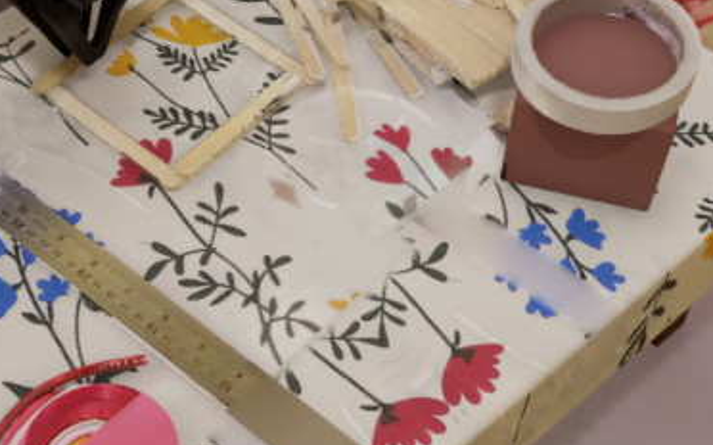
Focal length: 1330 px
Q: The wooden popsicle stick @ x=142, y=12 farther than the steel ruler @ x=280, y=413 by?
(1) 0.316 m
(2) 0.674 m
(3) 0.148 m
A: 3
Q: Which is farther away in this picture, the white tape roll @ x=658, y=6 or the red ribbon roll @ x=85, y=438?
(1) the red ribbon roll
(2) the white tape roll
A: 2
Q: Tell me the distance from the camera to the small brown box @ x=635, y=156.
(1) 2.774 m
(2) 0.705 m
(3) 1.398 m
A: 2
